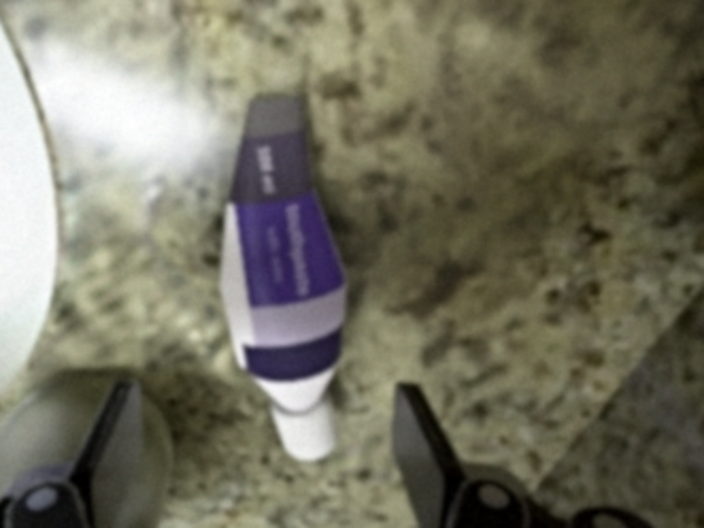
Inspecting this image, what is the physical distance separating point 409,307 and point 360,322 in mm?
20

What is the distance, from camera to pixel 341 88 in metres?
0.169

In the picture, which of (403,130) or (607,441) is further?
(607,441)

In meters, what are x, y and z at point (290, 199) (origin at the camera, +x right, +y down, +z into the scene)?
(-0.022, -0.023, 0.170)

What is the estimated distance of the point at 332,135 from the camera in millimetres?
176

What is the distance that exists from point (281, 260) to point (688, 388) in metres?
0.155

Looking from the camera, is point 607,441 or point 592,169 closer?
point 592,169

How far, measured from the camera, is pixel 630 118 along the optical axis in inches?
7.39

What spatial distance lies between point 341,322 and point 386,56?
0.310 feet

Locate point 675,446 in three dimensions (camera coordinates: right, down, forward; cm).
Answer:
(11.1, 6.2, 21.2)

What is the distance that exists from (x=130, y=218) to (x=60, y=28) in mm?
69

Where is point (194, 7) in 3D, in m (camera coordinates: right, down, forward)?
(-0.051, -0.083, 0.150)

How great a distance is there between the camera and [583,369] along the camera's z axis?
0.770ft

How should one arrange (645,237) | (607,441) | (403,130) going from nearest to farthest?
(403,130) → (645,237) → (607,441)

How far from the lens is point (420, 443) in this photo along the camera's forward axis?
0.413ft

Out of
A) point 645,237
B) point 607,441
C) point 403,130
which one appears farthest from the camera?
point 607,441

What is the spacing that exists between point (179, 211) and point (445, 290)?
107 millimetres

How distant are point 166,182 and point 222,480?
0.471 ft

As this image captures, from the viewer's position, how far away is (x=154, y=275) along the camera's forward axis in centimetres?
19.1

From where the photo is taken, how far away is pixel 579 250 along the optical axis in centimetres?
20.9

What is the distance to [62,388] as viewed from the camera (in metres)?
0.196

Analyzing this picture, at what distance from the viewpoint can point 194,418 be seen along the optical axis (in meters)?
0.224
